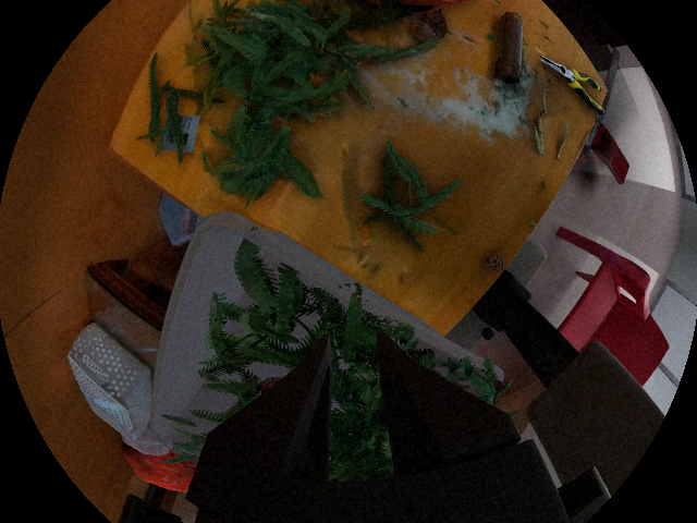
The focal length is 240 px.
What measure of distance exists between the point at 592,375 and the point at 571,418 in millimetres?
69

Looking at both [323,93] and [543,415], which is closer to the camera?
[323,93]

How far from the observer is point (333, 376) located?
141 mm

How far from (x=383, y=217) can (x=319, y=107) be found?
5.43 inches

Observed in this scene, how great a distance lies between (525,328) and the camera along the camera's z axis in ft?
1.482

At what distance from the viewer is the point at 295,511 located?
0.97 inches

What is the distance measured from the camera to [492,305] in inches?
23.32

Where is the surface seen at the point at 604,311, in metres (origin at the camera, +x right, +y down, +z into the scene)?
(1.094, 0.211, 0.604)

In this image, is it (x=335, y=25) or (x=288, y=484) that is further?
(x=335, y=25)

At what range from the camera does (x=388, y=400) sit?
0.286 ft

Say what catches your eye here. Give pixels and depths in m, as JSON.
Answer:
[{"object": "bushy green branch", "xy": [283, 161], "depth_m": 0.227}, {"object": "white perforated basket", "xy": [120, 386], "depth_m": 0.244}]

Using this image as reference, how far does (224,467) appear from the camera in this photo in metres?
0.030

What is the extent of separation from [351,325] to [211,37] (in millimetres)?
278

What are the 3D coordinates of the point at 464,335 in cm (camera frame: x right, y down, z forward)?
(39.3, 24.9, 73.4)

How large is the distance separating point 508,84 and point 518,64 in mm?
34

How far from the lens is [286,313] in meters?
0.159

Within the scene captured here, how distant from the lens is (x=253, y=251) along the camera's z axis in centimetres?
14.7

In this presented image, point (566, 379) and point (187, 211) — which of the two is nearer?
point (566, 379)
